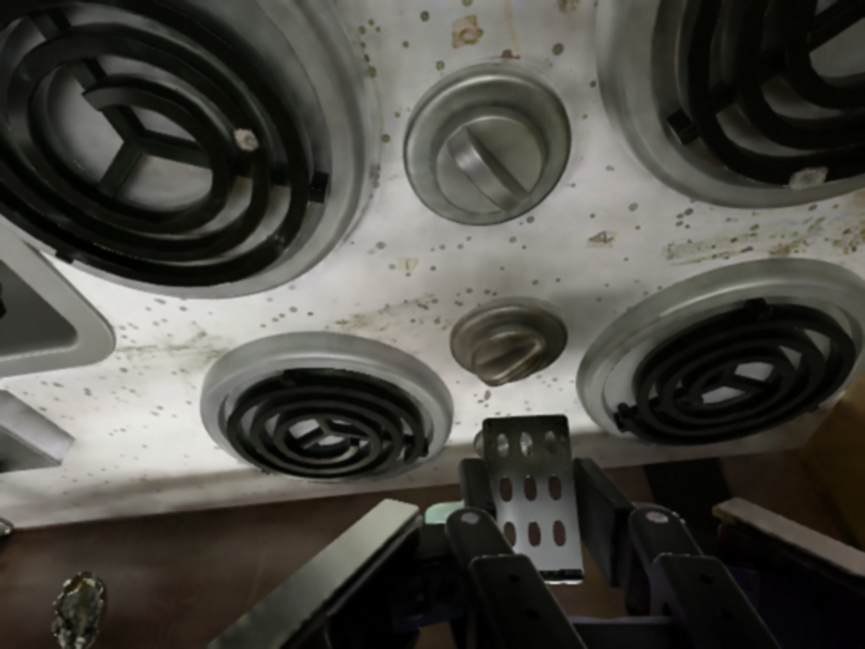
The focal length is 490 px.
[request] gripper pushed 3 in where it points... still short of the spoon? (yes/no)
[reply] yes
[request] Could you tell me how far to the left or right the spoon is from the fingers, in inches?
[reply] About 9 in left.
